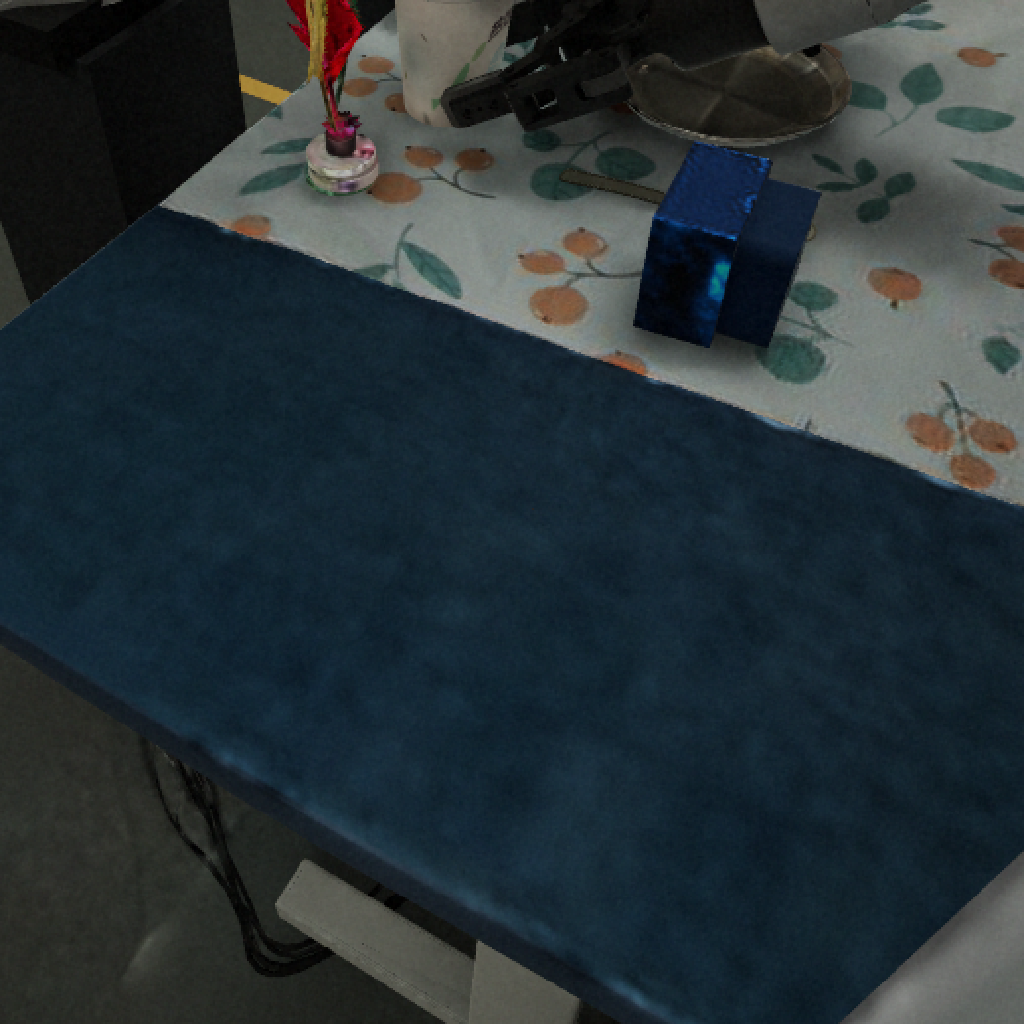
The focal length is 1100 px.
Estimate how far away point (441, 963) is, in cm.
96.9
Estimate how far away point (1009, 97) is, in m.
0.639
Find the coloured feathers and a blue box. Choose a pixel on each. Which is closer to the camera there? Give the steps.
Coloured feathers: at (327, 22), depth: about 52.3 cm
Blue box: at (712, 283), depth: about 47.4 cm
Compare the depths: 47.4 < 52.3
Closer to the camera: blue box
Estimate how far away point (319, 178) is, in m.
0.575
